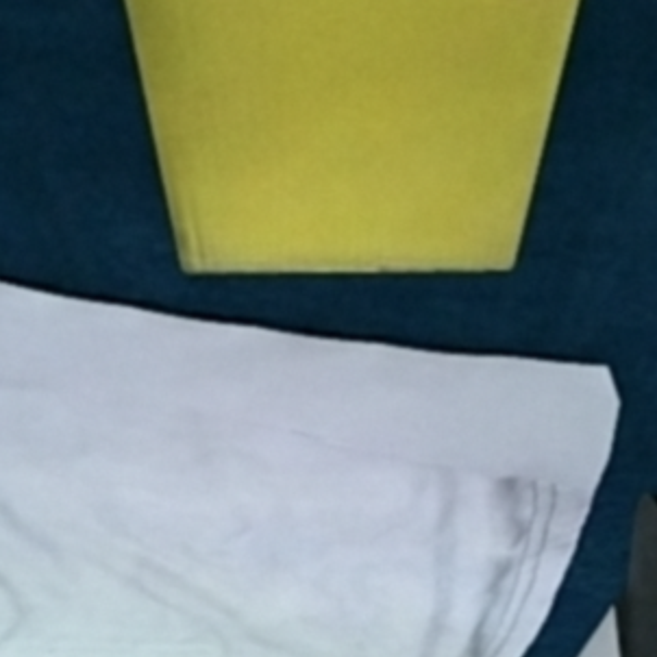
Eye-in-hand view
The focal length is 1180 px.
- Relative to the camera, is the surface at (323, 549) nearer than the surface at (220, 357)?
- Nope.
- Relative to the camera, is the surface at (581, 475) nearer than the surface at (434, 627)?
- Yep.
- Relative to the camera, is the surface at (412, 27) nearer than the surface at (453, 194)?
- Yep.
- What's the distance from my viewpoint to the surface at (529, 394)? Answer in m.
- Approximately 0.348 metres.
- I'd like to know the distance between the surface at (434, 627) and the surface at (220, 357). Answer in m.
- Best guess: 0.273 metres.
